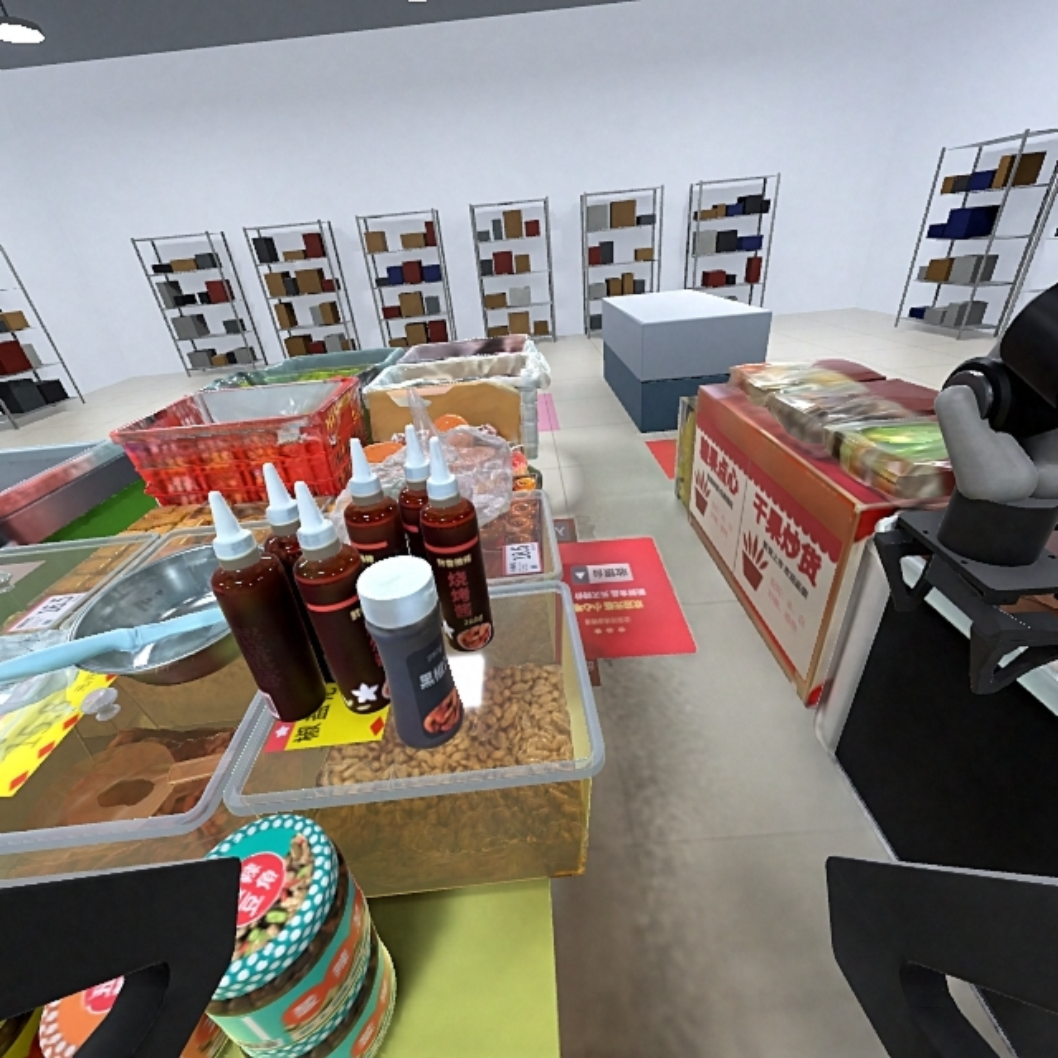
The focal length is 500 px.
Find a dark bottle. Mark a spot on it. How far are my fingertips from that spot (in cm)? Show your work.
Where the fingertips would meet: at (533, 904), depth ≈ 7.6 cm
Dark bottle: at (419, 673), depth ≈ 36.4 cm
Ahead = object depth - fingertip depth = 36.4 - 7.6 = 28.8 cm
Right of the fingertips ≈ -8.1 cm
Down from the fingertips ≈ 4.9 cm
Straight-line distance = √(ahead² + right² + down²) = √(28.8² + (-8.1)² + 4.9²) = 30.3 cm
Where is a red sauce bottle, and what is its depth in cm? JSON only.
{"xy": [290, 690], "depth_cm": 41.8}
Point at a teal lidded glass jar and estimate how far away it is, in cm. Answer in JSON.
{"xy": [247, 1022], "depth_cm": 29.2}
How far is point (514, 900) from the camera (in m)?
0.47
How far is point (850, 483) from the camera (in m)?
1.31
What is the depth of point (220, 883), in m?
0.07
